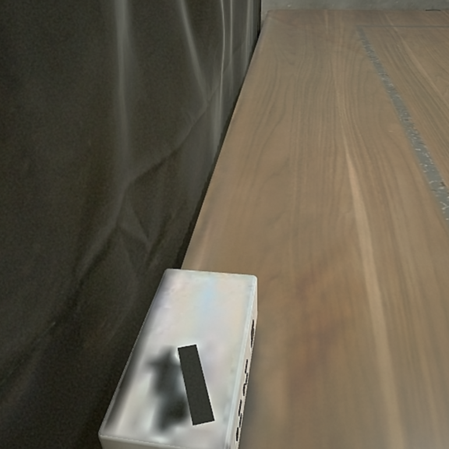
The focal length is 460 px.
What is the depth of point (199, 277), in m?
0.35
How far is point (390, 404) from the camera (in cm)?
30.9
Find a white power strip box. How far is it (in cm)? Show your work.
Position in the image: (210, 316)
Opposite edges: (130, 355), (248, 372)
Size in the image = sqrt((248 - 130)**2 + (372 - 355)**2) = 119 px
True size ~ 7.6 cm
Distance from the camera = focal length * true size / size in the image = 460 * 7.6 / 119 = 29.4 cm
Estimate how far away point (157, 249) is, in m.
0.48
